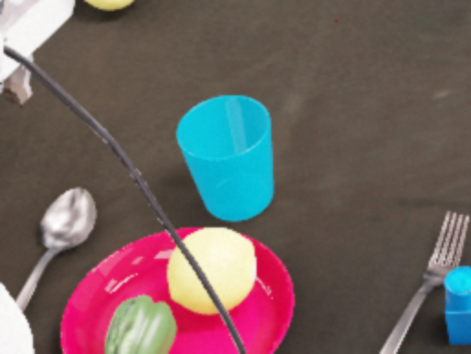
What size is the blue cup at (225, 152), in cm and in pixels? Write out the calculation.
Physical size: about 10.4 cm
Endpoints: (222, 95), (229, 219)
Apparent size = sqrt((229 - 222)^2 + (219 - 95)^2) = 124 px
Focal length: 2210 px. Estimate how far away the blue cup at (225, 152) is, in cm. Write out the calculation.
Distance from the camera = focal length * physical size / apparent size = 2210 * 10.4 / 124 = 185.4 cm
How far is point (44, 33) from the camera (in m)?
1.810
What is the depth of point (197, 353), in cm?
173.5
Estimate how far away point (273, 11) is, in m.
2.069
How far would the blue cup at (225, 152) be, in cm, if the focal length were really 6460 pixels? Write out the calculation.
Distance from the camera = focal length * physical size / apparent size = 6460 * 10.4 / 124 = 541.8 cm
